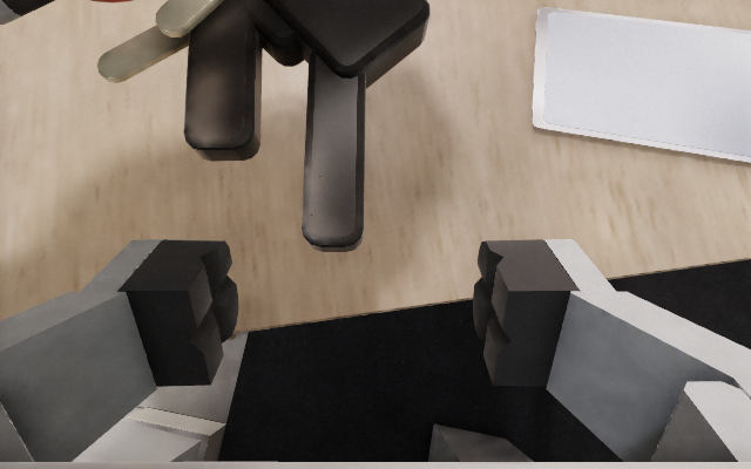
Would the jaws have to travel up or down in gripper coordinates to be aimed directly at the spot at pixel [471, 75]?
Up

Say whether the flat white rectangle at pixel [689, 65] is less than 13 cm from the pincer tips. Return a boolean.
False

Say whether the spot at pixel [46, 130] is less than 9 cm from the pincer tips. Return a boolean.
False

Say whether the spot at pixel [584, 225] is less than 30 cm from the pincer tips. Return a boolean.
True

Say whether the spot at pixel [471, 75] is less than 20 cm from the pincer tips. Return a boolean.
True

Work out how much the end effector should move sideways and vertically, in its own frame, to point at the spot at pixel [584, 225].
Right: 8.4 cm / down: 3.4 cm

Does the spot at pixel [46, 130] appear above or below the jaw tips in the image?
Above

